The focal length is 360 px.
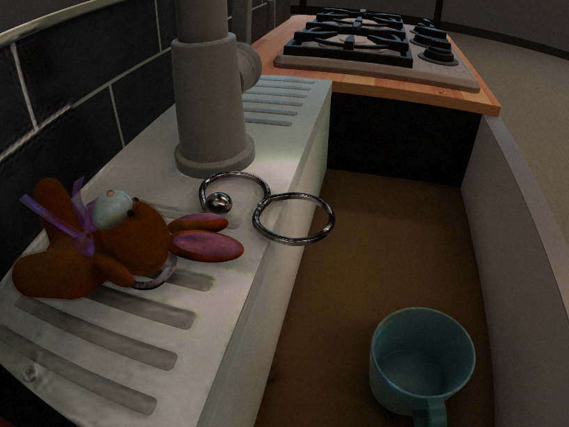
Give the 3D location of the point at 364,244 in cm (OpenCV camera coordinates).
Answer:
(6.7, 2.6, 29.7)

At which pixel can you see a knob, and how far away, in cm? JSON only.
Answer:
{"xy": [446, 54], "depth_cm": 34.2}

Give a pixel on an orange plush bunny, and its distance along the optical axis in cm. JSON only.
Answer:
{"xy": [98, 247], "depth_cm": 12.5}

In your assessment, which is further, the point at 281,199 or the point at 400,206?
the point at 400,206

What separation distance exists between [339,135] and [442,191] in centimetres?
12.2

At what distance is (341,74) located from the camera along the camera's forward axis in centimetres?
33.5

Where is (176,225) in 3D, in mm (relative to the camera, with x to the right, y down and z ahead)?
(-44, 5, 144)

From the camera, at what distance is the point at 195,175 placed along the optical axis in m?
0.198

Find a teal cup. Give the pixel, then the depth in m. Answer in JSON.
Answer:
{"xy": [412, 365], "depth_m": 0.207}

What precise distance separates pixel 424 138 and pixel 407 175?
0.157 feet

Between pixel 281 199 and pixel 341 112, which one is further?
pixel 341 112

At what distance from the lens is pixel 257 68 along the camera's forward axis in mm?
217

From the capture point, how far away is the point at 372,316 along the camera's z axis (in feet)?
0.793

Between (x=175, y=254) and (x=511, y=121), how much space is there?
6.027 ft

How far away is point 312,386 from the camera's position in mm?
207

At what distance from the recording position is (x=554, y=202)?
101.0 cm

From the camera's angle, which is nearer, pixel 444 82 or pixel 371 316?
pixel 371 316

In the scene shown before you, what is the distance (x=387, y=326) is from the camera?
0.654 feet

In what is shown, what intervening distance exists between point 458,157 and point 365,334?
212 mm

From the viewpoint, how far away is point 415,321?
8.06 inches

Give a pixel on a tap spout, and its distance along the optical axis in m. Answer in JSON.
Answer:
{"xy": [192, 11], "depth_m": 0.150}
